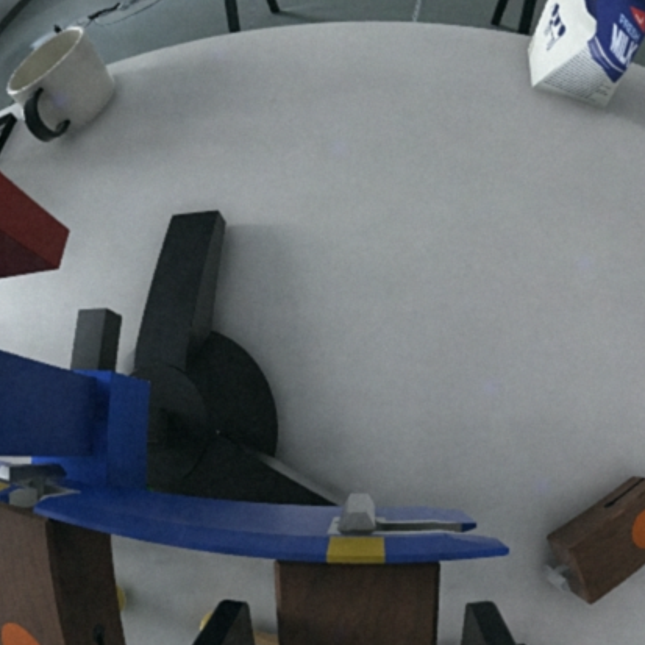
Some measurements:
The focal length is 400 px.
<question>The long bar at column 53, row 416 within 60 millimeters of the fingers' ends?</question>
<answer>No.</answer>
<question>Is the white cup at column 69, row 74 on the left or right of the gripper as seen in the photo?</question>
<answer>left</answer>
<question>Can you see if point column 317, row 32 is left of the fingertips?</question>
<answer>Yes.</answer>
<question>Say whether the arm needs to shift left or right to align with point column 17, row 322.</question>
<answer>left</answer>
<question>Please report the up or down distance, in the wrist camera image, between the gripper's pointing line and the white cup at column 69, row 74. Measure in mm.</question>
<answer>301 up</answer>
<question>Would a 91 millimeters advance of the TCP along its approach vector fall short of the white cup at column 69, row 74?</question>
<answer>Yes.</answer>
<question>i need the depth for point column 317, row 32
Measure in mm. Just the number.</question>
<answer>282</answer>
